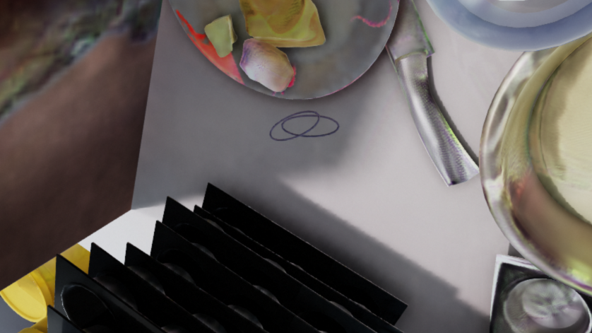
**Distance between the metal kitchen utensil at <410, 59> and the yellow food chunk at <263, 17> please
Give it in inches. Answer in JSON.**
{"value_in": 5.1}

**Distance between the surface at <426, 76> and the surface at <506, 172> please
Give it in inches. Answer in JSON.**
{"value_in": 4.1}

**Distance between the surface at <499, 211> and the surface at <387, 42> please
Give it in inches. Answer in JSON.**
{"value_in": 6.6}

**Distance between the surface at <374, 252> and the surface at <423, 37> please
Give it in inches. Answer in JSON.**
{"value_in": 9.0}

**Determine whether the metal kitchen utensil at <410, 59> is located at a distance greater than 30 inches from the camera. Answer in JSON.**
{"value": false}

